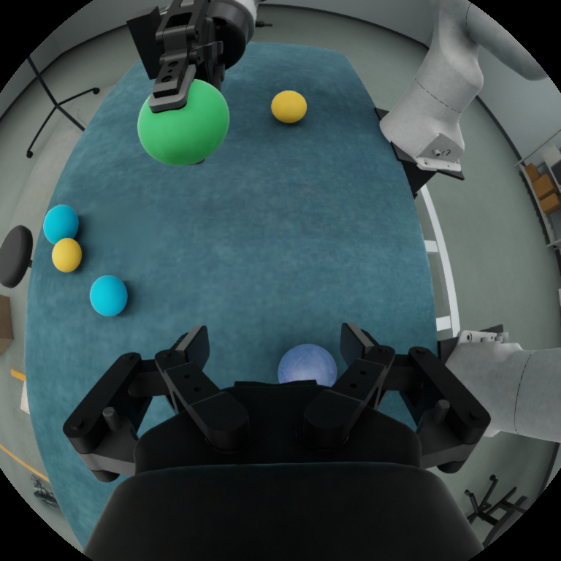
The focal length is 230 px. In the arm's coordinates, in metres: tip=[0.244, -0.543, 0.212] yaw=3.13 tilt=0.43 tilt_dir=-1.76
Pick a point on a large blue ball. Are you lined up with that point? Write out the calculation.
Large blue ball: pixel (61, 228)
Going straight down, the gripper lands at: (266, 335)
Offset right in the picture ≈ -0.300 m
Offset up in the picture ≈ 0.133 m
Picture right, in the arm's axes = (cos(yaw), sin(yaw)) = (cos(3.13), sin(3.13)) = (-1.000, 0.012)
Picture up, in the arm's axes = (-sin(yaw), cos(yaw)) = (-0.012, -1.000)
Move = offset right × picture right + offset up × picture up = -0.300 × (-1.000, 0.012) + 0.133 × (-0.012, -1.000) = (0.298, -0.137) m
Target = tip + move = (0.244, -0.543) + (0.298, -0.137) = (0.542, -0.680) m
Distance to move = √(0.298² + (-0.137)²) = 0.328 m
Lined up (within 0.02 m)? 0.328 ≥ 0.02, so no
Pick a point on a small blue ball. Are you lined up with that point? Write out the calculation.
Small blue ball: pixel (110, 297)
Going straight down, the gripper lands at: (266, 335)
Offset right in the picture ≈ -0.180 m
Offset up in the picture ≈ 0.036 m
Picture right, in the arm's axes = (cos(yaw), sin(yaw)) = (cos(3.13), sin(3.13)) = (-1.000, 0.012)
Picture up, in the arm's axes = (-sin(yaw), cos(yaw)) = (-0.012, -1.000)
Move = offset right × picture right + offset up × picture up = -0.180 × (-1.000, 0.012) + 0.036 × (-0.012, -1.000) = (0.180, -0.038) m
Target = tip + move = (0.244, -0.543) + (0.180, -0.038) = (0.424, -0.581) m
Distance to move = √(0.180² + (-0.038)²) = 0.184 m
Lined up (within 0.02 m)? 0.184 ≥ 0.02, so no
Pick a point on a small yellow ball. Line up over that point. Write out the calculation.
Small yellow ball: pixel (68, 256)
Going straight down, the gripper lands at: (266, 335)
Offset right in the picture ≈ -0.276 m
Offset up in the picture ≈ 0.091 m
Picture right, in the arm's axes = (cos(yaw), sin(yaw)) = (cos(3.13), sin(3.13)) = (-1.000, 0.012)
Picture up, in the arm's axes = (-sin(yaw), cos(yaw)) = (-0.012, -1.000)
Move = offset right × picture right + offset up × picture up = -0.276 × (-1.000, 0.012) + 0.091 × (-0.012, -1.000) = (0.275, -0.094) m
Target = tip + move = (0.244, -0.543) + (0.275, -0.094) = (0.519, -0.637) m
Distance to move = √(0.275² + (-0.094)²) = 0.291 m
Lined up to begin with (within 0.02 m)? 0.291 ≥ 0.02, so no
